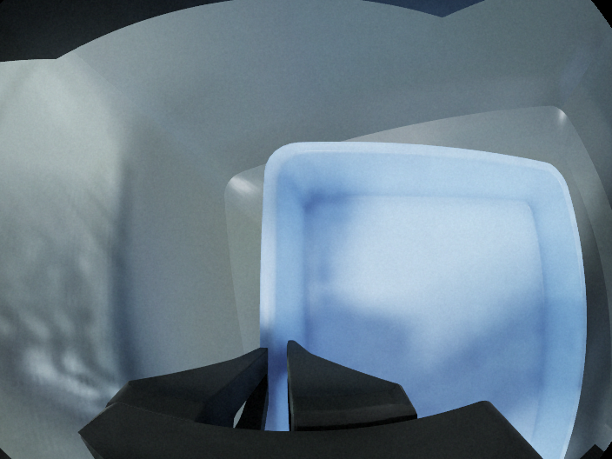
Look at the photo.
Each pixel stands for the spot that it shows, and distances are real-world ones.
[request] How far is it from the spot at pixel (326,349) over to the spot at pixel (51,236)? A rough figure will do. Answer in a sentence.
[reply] The straight-line distance between the spot at pixel (326,349) and the spot at pixel (51,236) is 0.14 metres.
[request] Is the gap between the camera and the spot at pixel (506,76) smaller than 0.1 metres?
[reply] nope
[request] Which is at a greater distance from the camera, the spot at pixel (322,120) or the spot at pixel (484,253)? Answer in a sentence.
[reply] Checking the spot at pixel (322,120) against the spot at pixel (484,253), the farther from the camera turns out to be the spot at pixel (322,120).
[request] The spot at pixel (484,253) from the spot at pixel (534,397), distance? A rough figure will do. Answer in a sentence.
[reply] The distance of the spot at pixel (484,253) from the spot at pixel (534,397) is about 0.12 metres.
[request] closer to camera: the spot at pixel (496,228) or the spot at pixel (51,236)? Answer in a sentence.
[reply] Looking at the spot at pixel (496,228) and the spot at pixel (51,236), the camera sits closer to the spot at pixel (51,236).
